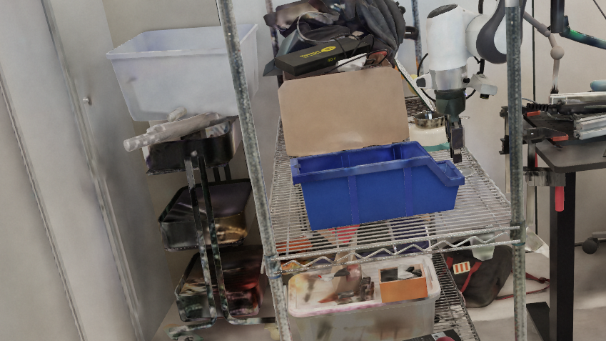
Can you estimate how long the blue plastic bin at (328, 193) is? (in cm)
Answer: 34 cm
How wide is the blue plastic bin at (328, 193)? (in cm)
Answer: 17 cm
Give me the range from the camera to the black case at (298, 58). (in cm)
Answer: 219 cm
